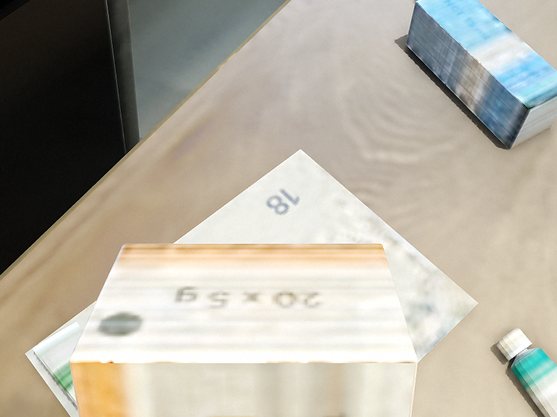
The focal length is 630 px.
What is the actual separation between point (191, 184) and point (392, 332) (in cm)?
29.4

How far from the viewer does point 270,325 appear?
14.6 centimetres

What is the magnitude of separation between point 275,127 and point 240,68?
63 mm

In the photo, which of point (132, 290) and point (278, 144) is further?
point (278, 144)

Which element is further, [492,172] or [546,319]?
[492,172]

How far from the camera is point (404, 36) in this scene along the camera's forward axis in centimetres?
49.4

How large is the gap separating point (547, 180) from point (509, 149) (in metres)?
0.033

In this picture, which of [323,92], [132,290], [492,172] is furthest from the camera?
[323,92]

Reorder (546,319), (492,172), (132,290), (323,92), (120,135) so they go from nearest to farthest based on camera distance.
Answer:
(132,290) < (546,319) < (492,172) < (323,92) < (120,135)

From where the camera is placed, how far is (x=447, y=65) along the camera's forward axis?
454 millimetres

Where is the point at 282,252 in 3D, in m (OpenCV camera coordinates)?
(0.001, 0.012, 0.177)

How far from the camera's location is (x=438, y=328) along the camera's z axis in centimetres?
36.7

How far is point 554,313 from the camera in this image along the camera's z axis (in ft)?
1.227

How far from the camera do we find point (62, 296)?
381 millimetres

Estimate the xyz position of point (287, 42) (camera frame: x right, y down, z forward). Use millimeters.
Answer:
(7, -128, 491)

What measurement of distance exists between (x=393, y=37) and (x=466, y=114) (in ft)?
0.293

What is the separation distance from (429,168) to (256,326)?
1.008 feet

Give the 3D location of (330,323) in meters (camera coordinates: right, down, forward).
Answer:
(0.012, 0.027, 0.147)

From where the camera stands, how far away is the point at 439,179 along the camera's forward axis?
0.424 metres

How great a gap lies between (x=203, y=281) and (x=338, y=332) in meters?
0.040

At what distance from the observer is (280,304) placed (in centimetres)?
15.4

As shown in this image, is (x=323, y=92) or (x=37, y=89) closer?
(x=37, y=89)

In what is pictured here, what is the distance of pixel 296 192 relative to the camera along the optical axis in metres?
0.417
